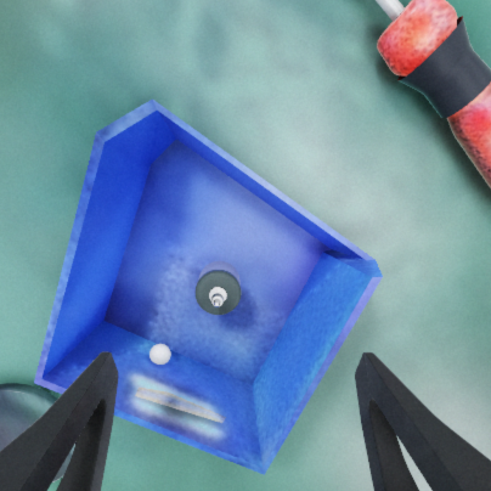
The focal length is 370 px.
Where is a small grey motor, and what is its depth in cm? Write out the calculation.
Location: (225, 282)
Edge pixels: (195, 288), (240, 288)
Apparent span = 240 − 195 = 45 px
Real span ≈ 2.0 cm
Depth = focal length × real span / apparent span = 370 × 2.0 / 45 = 16.4 cm
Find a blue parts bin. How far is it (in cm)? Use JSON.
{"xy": [123, 267], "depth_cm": 18.9}
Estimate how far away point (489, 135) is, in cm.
15.1
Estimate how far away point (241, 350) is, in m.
0.204
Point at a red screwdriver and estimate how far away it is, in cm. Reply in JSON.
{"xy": [468, 85], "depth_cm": 14.5}
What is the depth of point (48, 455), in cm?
8.5
